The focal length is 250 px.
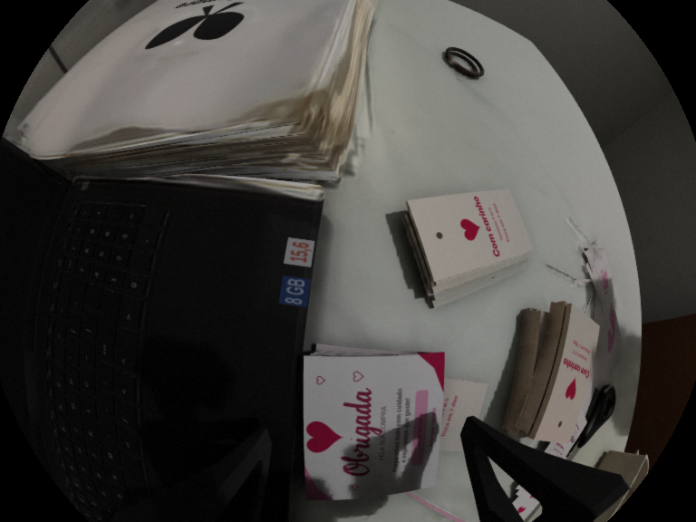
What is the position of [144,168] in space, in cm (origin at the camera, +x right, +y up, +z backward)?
(-12.8, 5.8, -11.6)

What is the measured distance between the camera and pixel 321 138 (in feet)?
0.453

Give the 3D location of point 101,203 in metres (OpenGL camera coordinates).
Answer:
(-0.176, 0.041, -0.116)

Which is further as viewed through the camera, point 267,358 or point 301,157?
point 301,157

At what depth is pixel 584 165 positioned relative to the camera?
225 millimetres

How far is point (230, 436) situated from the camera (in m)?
0.098

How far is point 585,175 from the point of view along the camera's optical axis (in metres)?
0.219

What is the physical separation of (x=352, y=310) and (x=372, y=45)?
0.278m

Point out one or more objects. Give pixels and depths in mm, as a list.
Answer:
- black handled scissors (602,394): 135 mm
- dark round band (449,53): 216 mm
- large thank you cards (382,417): 105 mm

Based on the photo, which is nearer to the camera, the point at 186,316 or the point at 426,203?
the point at 186,316

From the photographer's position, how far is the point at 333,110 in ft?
0.482

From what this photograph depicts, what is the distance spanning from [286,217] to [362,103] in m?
0.123

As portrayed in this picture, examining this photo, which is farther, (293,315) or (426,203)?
(426,203)

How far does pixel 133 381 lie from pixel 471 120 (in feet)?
1.068

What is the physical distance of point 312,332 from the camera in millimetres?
131

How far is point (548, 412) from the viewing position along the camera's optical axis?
9.7 cm

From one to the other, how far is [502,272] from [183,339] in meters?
0.195

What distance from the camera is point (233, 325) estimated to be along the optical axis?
11.3 cm
